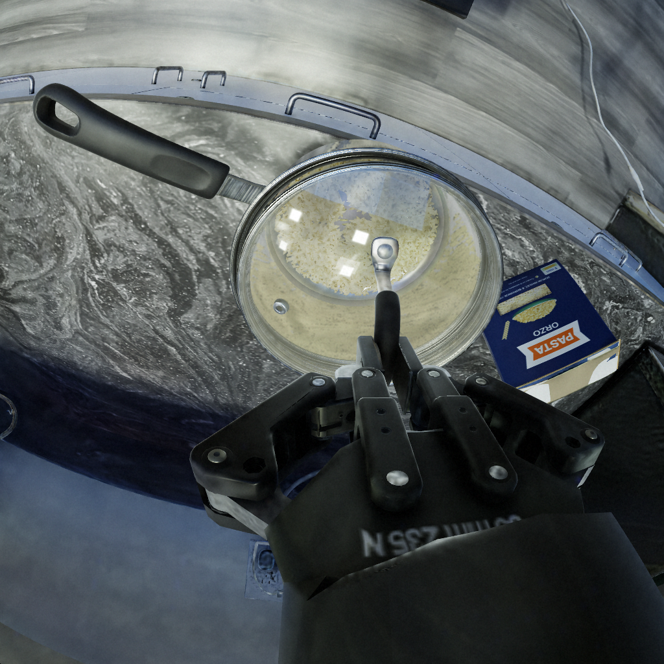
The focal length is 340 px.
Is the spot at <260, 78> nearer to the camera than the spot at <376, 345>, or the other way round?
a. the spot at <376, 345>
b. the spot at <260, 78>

a. the spot at <376, 345>

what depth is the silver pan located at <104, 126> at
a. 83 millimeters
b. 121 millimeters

b. 121 millimeters

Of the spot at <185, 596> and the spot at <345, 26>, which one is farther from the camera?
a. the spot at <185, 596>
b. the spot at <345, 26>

b. the spot at <345, 26>

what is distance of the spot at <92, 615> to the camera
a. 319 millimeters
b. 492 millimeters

a. 319 millimeters

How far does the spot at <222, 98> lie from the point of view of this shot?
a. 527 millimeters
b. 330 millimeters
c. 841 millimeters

b. 330 millimeters

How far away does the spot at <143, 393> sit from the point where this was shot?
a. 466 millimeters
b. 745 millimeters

a. 466 millimeters

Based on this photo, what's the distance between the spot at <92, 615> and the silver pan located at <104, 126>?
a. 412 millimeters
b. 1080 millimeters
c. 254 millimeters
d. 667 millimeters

d. 667 millimeters

